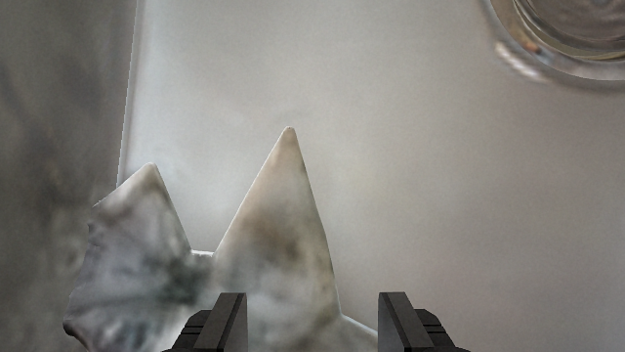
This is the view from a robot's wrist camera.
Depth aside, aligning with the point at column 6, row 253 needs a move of 110 millimetres to the left and 8 millimetres up.
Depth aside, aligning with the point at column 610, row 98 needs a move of 127 millimetres to the right and 64 millimetres up.
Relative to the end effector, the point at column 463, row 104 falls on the right.
